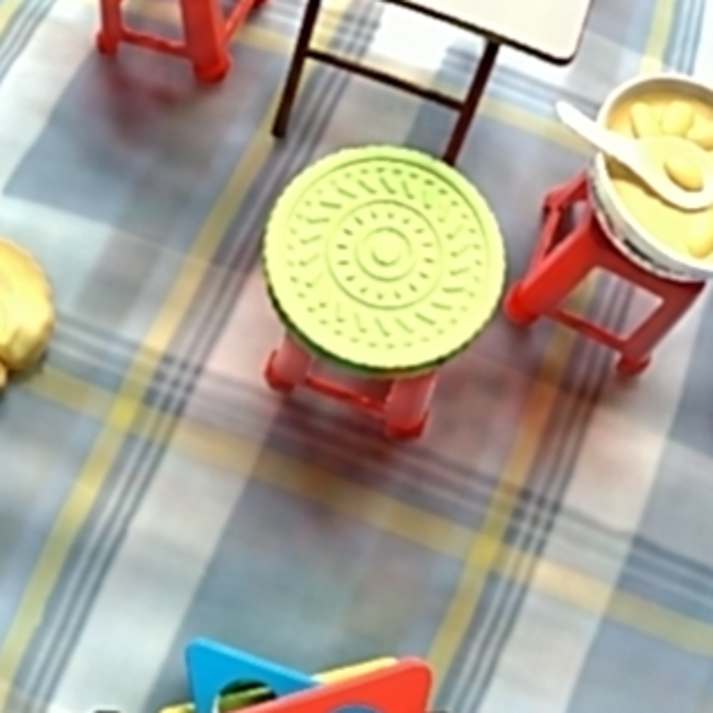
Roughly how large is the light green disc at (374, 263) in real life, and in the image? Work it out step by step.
Physical span ≈ 4.4 cm
Edges: (262, 263), (504, 263)
Span in the image = 504 - 262 = 242 px
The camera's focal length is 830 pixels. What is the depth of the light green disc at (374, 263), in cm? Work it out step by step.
Depth = focal length × physical span / span in the image = 830 × 4.4 / 242 = 15.1 cm
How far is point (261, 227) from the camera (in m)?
0.20
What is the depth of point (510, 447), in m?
0.19
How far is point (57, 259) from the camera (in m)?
0.20
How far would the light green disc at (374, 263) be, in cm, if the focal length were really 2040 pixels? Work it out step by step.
Depth = focal length × physical span / span in the image = 2040 × 4.4 / 242 = 37.1 cm
